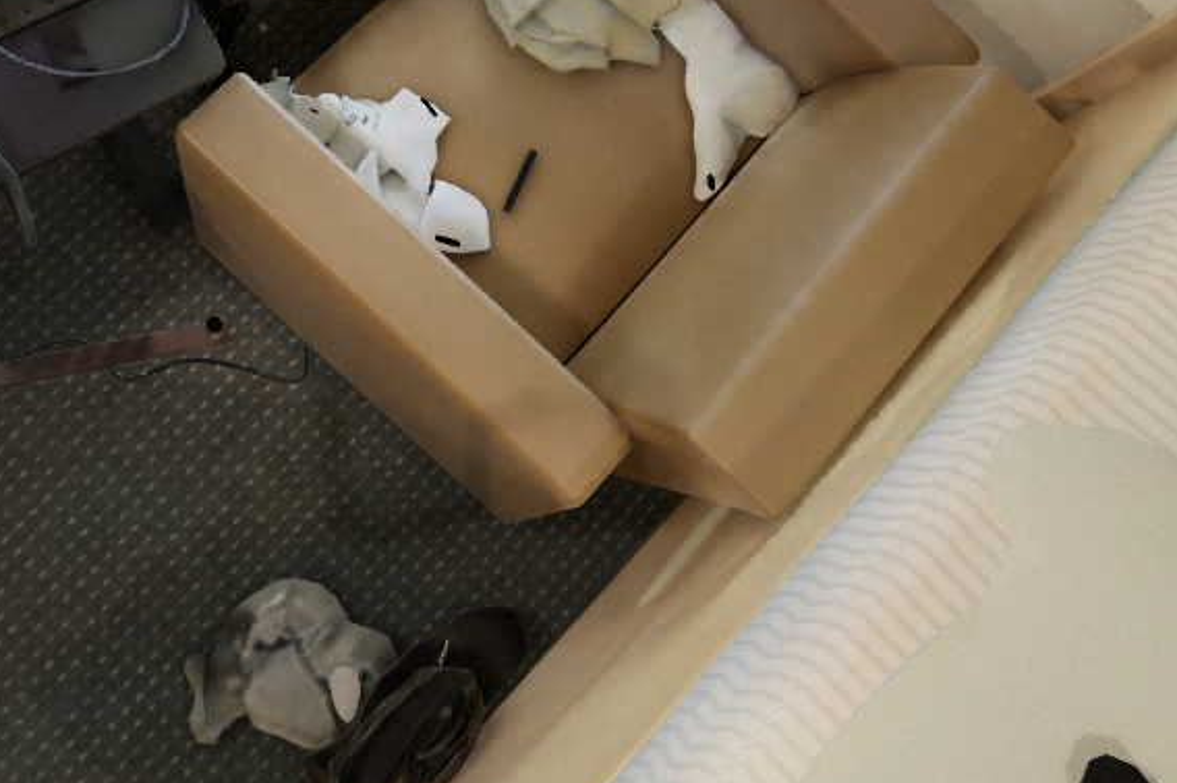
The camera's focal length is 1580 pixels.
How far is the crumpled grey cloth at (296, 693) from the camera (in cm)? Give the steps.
True size ≈ 21.8 cm
Opposite edges: (225, 625), (340, 735)
Size in pixels = sqrt((340 - 225)^2 + (735 - 625)^2) = 159 px
Depth = focal length * true size / size in pixels = 1580 * 21.8 / 159 = 216.6 cm
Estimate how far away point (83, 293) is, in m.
2.29
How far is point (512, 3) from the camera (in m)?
2.03
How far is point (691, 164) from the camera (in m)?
2.10
